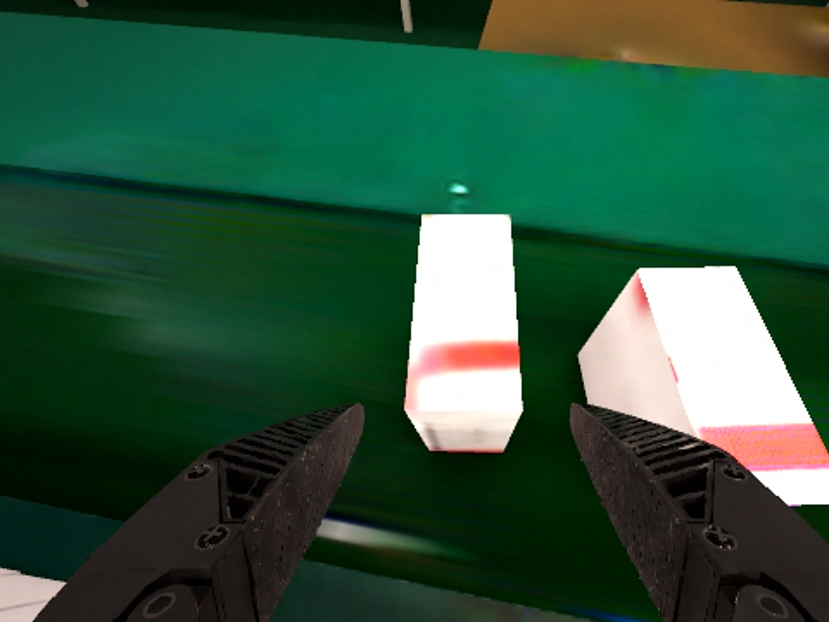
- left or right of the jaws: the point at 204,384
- Left
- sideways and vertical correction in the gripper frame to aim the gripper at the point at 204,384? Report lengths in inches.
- Left 9.4 in, then down 2.7 in
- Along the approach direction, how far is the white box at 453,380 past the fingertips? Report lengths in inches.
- Roughly 1.6 in
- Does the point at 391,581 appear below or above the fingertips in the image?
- Below
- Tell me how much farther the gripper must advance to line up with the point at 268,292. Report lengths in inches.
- Roughly 9.3 in
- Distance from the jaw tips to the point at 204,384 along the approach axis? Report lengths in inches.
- Roughly 6.6 in
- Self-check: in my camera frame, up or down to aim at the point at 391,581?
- Down
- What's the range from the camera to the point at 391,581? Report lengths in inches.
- Roughly 10.0 in
